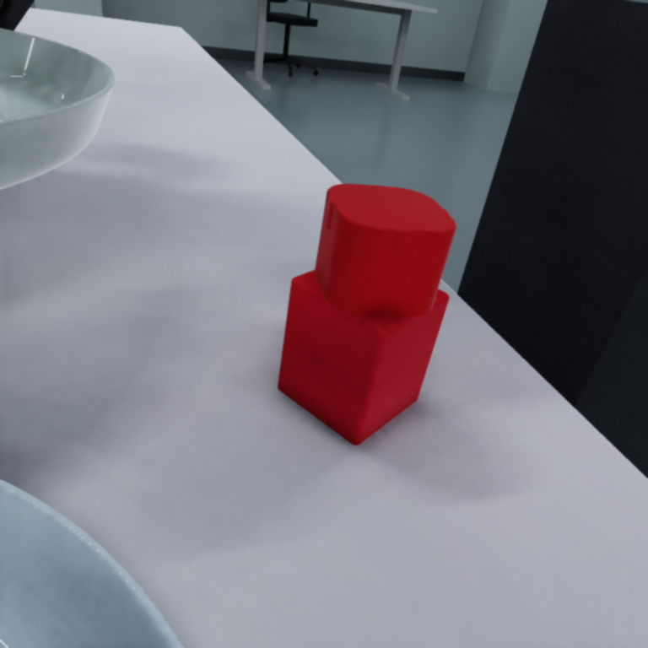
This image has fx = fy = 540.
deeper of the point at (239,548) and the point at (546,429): The point at (546,429)
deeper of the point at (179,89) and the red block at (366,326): The point at (179,89)
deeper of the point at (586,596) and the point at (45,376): The point at (45,376)
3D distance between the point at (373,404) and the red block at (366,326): 0.9 in
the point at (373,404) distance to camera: 5.4 in
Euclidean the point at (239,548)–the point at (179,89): 18.2 in
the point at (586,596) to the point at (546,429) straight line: 2.1 in
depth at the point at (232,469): 5.1 in
